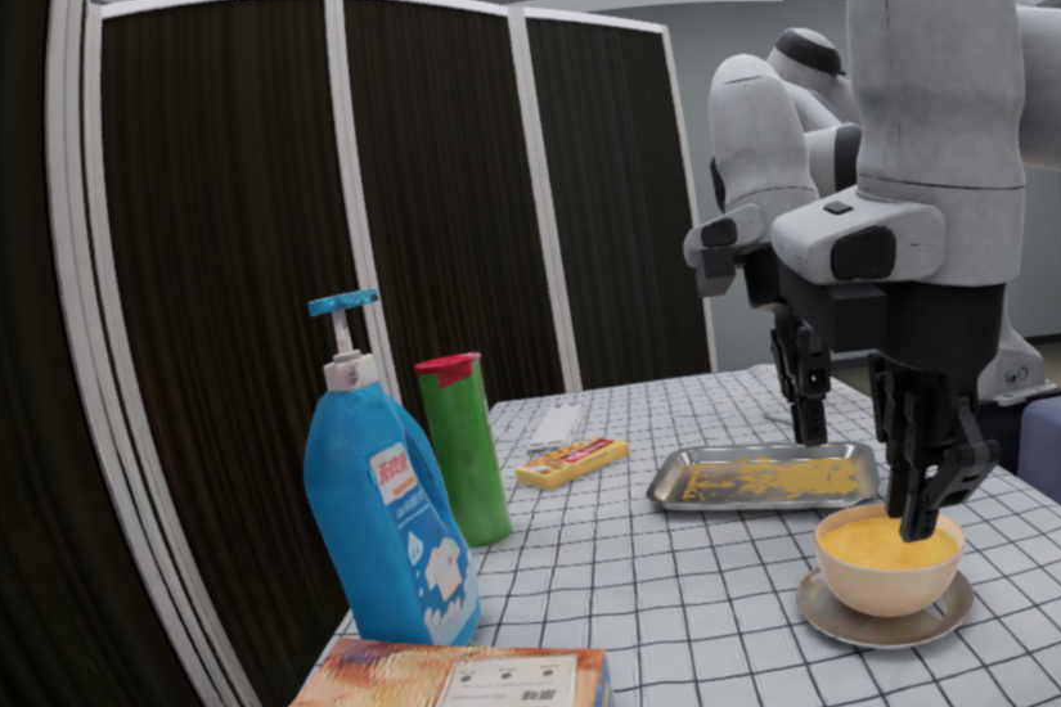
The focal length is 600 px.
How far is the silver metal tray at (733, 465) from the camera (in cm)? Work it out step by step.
Physical size ~ 26.0 cm
Opposite edges: (653, 478), (878, 473)
Size in pixels = sqrt((878 - 653)**2 + (478 - 473)**2) = 225 px
Depth = focal length * physical size / size in pixels = 600 * 26.0 / 225 = 69.3 cm
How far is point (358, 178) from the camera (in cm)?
107.1
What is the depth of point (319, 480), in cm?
34.8
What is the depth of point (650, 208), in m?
1.646
